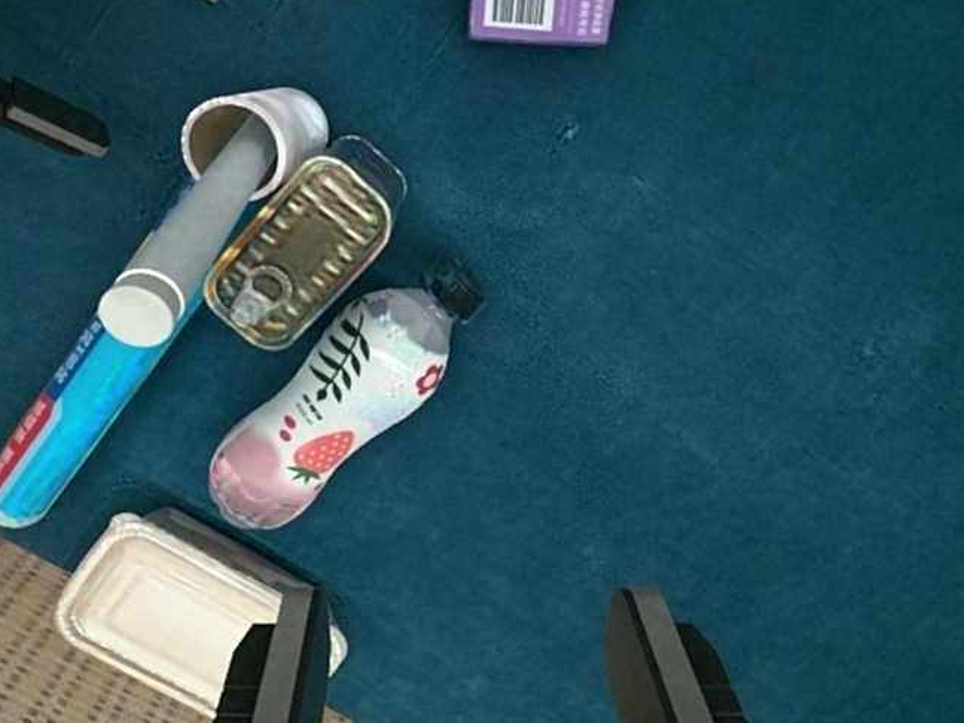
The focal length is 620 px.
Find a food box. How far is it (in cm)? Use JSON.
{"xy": [232, 555], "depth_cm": 43.7}
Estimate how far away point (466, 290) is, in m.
0.328
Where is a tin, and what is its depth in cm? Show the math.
Position in the image: (393, 192)
Endpoints: (266, 204), (352, 281)
Size in the image = sqrt((352 - 266)**2 + (281 - 204)**2) = 115 px
True size ~ 5.3 cm
Distance from the camera = focal length * true size / size in the image = 620 * 5.3 / 115 = 28.6 cm
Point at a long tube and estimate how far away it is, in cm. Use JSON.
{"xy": [186, 244], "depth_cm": 19.6}
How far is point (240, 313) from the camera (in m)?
0.302
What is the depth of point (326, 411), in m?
0.343
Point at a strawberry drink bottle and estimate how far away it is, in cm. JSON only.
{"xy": [389, 368], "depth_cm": 32.7}
